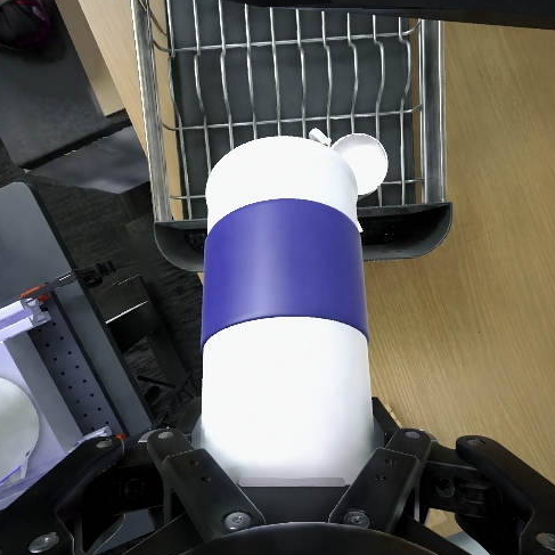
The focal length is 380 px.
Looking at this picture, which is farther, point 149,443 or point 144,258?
point 144,258

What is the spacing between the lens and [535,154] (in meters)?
0.520

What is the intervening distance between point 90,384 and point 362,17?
0.649m

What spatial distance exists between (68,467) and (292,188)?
13.4 centimetres

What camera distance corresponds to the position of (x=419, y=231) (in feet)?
1.444

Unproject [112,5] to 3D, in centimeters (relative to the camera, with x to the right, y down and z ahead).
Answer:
(-21.7, -35.8, 49.5)

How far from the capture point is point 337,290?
6.12 inches

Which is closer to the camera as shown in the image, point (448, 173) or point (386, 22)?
point (386, 22)

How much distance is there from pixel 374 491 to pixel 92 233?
1.370 m

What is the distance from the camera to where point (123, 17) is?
0.497 m

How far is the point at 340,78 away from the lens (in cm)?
47.6

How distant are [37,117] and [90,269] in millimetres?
322

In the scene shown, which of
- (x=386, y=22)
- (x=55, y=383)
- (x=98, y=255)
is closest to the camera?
(x=386, y=22)

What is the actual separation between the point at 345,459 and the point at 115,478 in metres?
0.074

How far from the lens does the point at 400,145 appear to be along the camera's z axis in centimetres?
47.1

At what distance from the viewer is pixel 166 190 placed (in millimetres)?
442

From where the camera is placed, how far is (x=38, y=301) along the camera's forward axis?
57.1 centimetres

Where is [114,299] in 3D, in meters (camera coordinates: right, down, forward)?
(-0.565, 0.076, 1.307)

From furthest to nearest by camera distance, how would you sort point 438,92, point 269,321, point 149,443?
point 438,92 → point 269,321 → point 149,443

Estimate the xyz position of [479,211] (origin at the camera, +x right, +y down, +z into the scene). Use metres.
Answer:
(0.282, -0.092, 0.529)

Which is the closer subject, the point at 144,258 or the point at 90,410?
the point at 90,410

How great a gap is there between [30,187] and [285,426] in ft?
2.027

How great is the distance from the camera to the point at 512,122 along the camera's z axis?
1.690 feet
